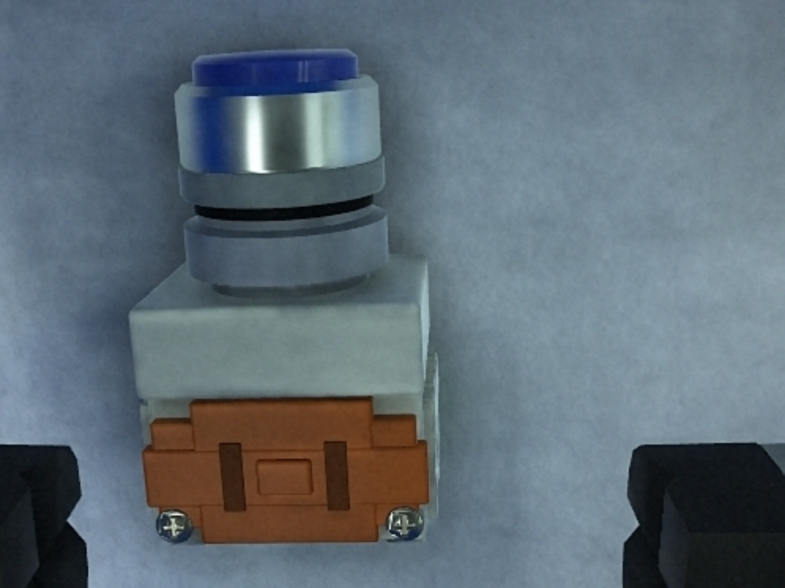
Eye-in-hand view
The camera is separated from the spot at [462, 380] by 164mm.
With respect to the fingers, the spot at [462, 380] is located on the right.
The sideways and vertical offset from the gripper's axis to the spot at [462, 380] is 14mm to the right and 17mm down.
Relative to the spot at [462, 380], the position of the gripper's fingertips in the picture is lower.
